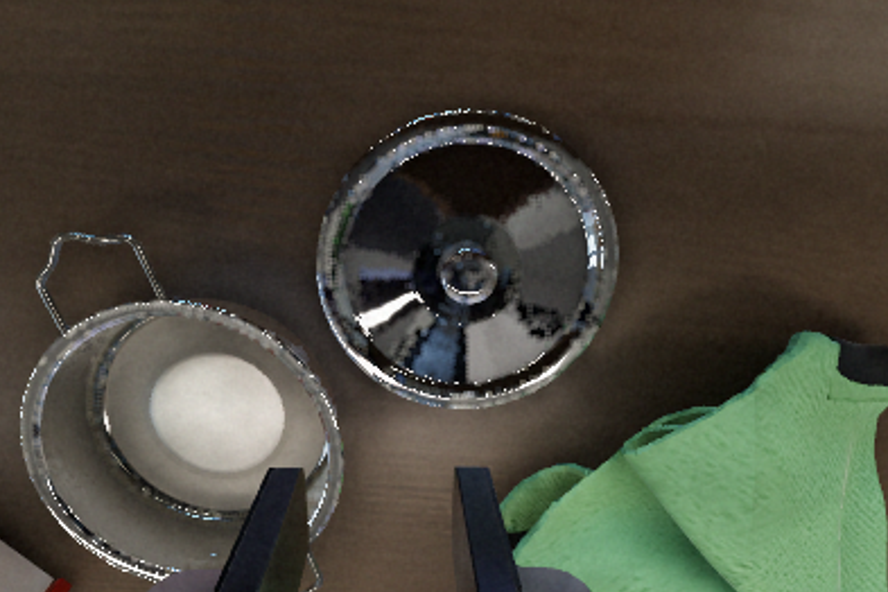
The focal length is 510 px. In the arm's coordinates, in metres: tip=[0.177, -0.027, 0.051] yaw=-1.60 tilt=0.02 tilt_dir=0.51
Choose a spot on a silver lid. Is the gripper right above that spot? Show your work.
Silver lid: at (432, 297)
Where the gripper would land: (391, 388)
Error right in the image ≈ 0.014 m
Error up in the image ≈ 0.033 m
Image right, in the arm's axes = (cos(yaw), sin(yaw)) = (cos(-1.60), sin(-1.60)) = (-0.029, -1.000)
Image up, in the arm's axes = (-sin(yaw), cos(yaw)) = (1.000, -0.029)
Move = error right × image right + error up × image up = 0.014 × (-0.029, -1.000) + 0.033 × (1.000, -0.029) = (0.033, -0.015) m
Goal = tip + move = (0.177, -0.027) + (0.033, -0.015) = (0.210, -0.042) m
Distance to move = √(0.033² + (-0.015)²) = 0.036 m
Lined up (within 0.02 m)? 0.036 ≥ 0.02, so no
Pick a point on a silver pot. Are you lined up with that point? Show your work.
Silver pot: at (175, 382)
Where the gripper would land: (391, 388)
Error right in the image ≈ -0.077 m
Error up in the image ≈ 0.002 m
Image right, in the arm's axes = (cos(yaw), sin(yaw)) = (cos(-1.60), sin(-1.60)) = (-0.029, -1.000)
Image up, in the arm's axes = (-sin(yaw), cos(yaw)) = (1.000, -0.029)
Move = error right × image right + error up × image up = -0.077 × (-0.029, -1.000) + 0.002 × (1.000, -0.029) = (0.004, 0.077) m
Goal = tip + move = (0.177, -0.027) + (0.004, 0.077) = (0.181, 0.050) m
Distance to move = √(0.004² + 0.077²) = 0.077 m
Lined up (within 0.02 m)? 0.077 ≥ 0.02, so no
